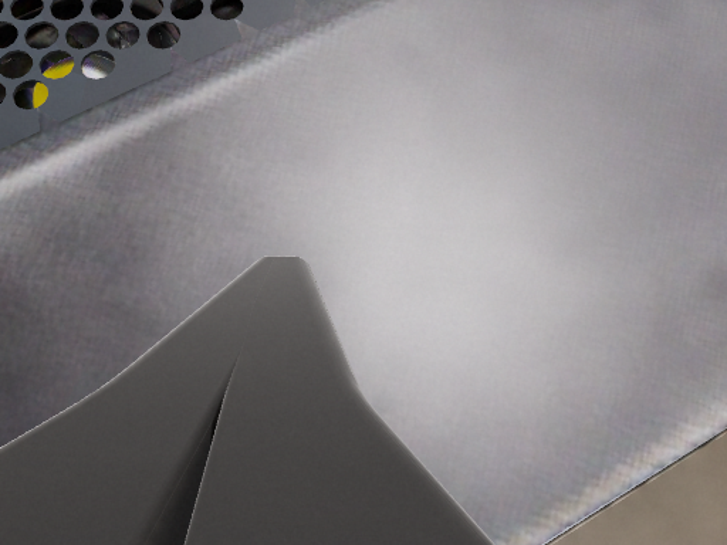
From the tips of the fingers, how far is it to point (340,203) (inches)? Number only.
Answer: 1.4
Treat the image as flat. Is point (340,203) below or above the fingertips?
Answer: above
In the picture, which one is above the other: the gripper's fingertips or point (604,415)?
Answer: the gripper's fingertips
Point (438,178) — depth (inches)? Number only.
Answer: 4.5
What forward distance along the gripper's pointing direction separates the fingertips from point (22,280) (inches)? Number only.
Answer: 0.9
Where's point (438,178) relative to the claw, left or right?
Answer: right
